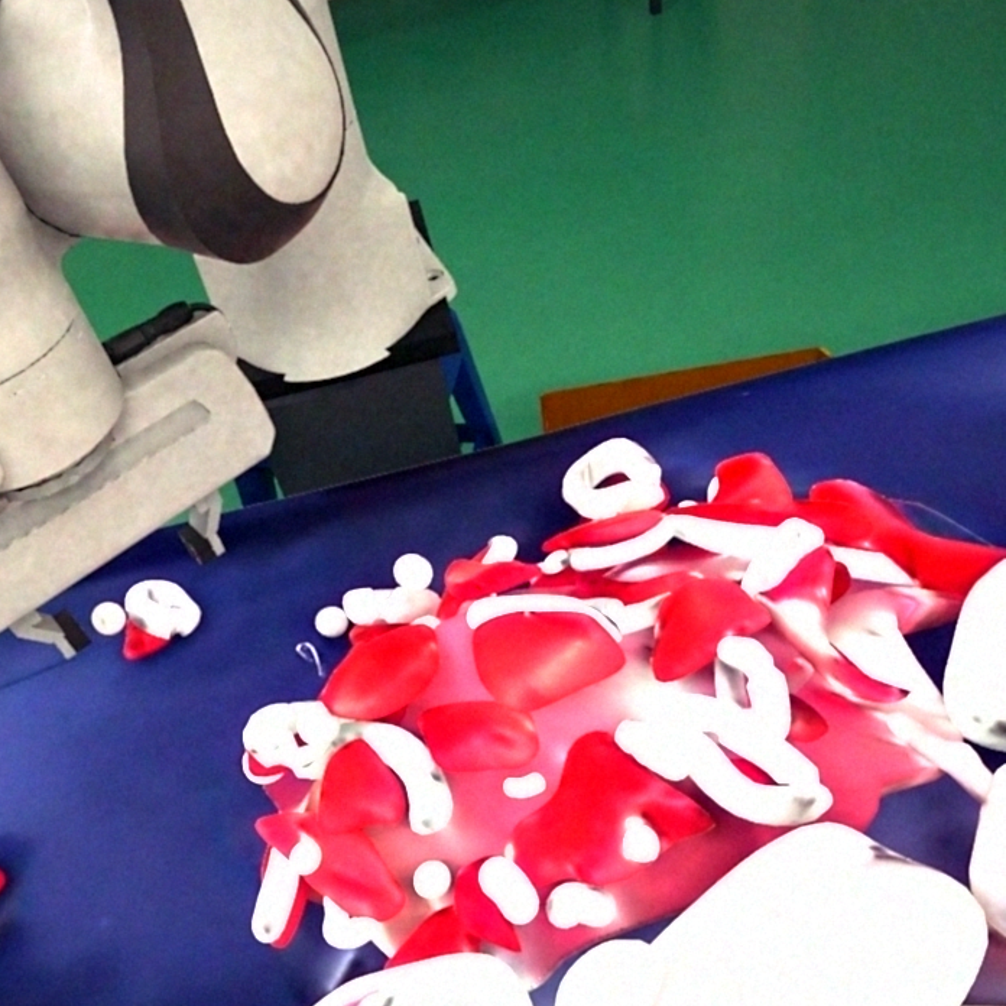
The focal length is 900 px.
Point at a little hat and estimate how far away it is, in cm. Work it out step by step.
Pixel: (635, 471)
Endpoints: (563, 488), (660, 471)
Apparent size = √((660 - 563)² + (488 - 471)²) = 98 px
Physical size ≈ 5.4 cm
Distance from the camera = focal length · physical size / apparent size = 900 · 5.4 / 98 = 49.6 cm
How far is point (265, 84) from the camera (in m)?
0.304
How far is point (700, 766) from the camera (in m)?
0.334
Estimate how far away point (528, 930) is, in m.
0.340
